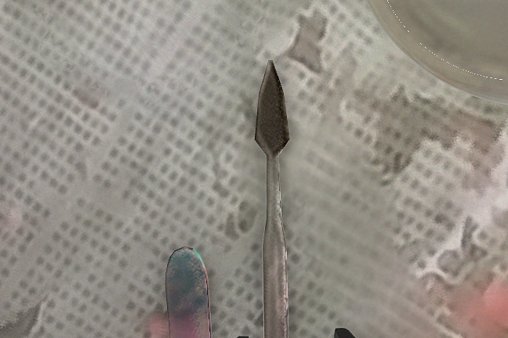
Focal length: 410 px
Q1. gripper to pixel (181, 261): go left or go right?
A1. Left.

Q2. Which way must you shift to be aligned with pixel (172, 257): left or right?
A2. Left.

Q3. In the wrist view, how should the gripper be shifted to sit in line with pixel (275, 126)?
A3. 0 cm left, then 5 cm up.

